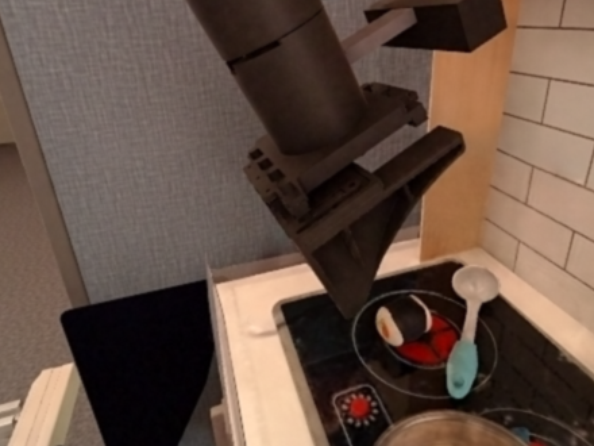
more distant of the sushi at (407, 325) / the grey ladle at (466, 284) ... The grey ladle
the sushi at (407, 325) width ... 4.1 centimeters
